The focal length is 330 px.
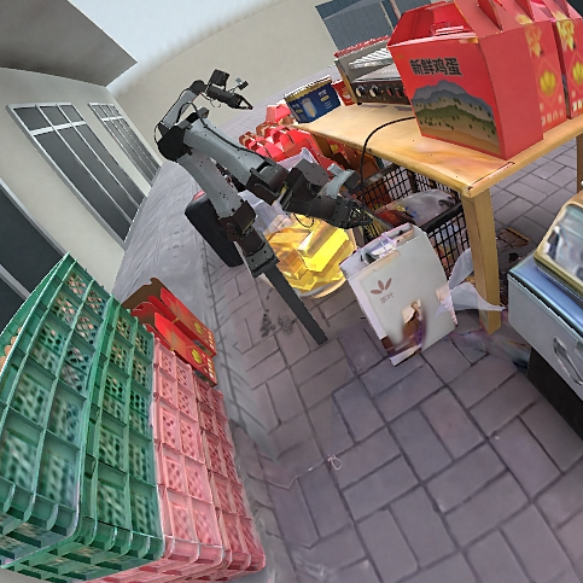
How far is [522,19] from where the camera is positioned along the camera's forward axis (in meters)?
0.366

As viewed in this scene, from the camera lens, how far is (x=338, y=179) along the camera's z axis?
0.698 metres

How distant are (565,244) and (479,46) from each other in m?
0.350

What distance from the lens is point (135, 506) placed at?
1.445 feet

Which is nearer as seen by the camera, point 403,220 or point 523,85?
point 523,85

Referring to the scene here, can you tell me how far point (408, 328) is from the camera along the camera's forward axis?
2.916 ft

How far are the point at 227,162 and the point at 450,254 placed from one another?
77.4 centimetres

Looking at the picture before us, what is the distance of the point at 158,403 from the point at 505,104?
952 mm

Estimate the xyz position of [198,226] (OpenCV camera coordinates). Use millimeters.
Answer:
(-498, -353, 1704)

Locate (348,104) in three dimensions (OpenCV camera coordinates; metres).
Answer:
(0.226, -0.813, 1.257)

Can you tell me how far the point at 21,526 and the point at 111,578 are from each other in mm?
359

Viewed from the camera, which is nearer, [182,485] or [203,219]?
[182,485]

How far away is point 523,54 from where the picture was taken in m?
0.384

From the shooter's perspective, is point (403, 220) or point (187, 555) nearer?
point (187, 555)

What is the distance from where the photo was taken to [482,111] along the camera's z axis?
18.84 inches

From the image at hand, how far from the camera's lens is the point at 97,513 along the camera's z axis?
36.0 cm

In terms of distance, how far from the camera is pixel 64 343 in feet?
1.769
